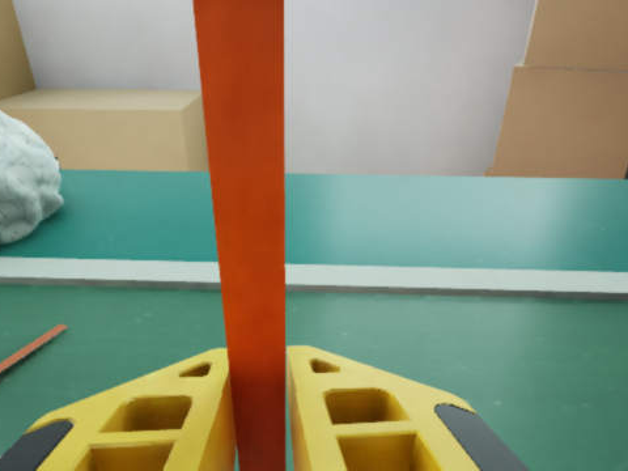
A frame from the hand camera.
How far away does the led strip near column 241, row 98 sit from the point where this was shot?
0.05 meters
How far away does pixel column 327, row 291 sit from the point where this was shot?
0.46 meters
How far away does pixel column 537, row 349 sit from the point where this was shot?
0.39 meters
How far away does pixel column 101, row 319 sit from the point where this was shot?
0.42 meters
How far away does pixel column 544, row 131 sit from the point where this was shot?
1.57 meters
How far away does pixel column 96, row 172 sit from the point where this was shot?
0.76 meters
